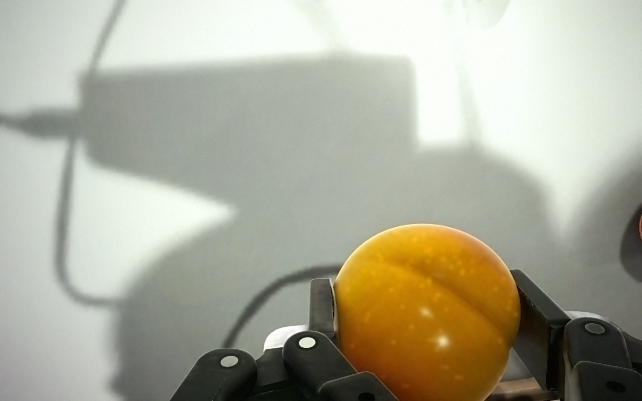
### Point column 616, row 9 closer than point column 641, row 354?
No

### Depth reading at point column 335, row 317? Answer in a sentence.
In camera coordinates, point column 335, row 317 has a depth of 136 millimeters.

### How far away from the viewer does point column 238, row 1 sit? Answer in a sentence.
From the lens, point column 238, row 1 is about 217 millimeters away.

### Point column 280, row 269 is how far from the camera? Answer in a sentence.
Relative to the camera, point column 280, row 269 sits at a depth of 251 millimeters.

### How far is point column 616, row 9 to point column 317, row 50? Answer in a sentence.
As the crow flies, point column 616, row 9 to point column 317, row 50 is 133 millimeters.

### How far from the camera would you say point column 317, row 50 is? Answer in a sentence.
Point column 317, row 50 appears at a camera distance of 222 millimeters.

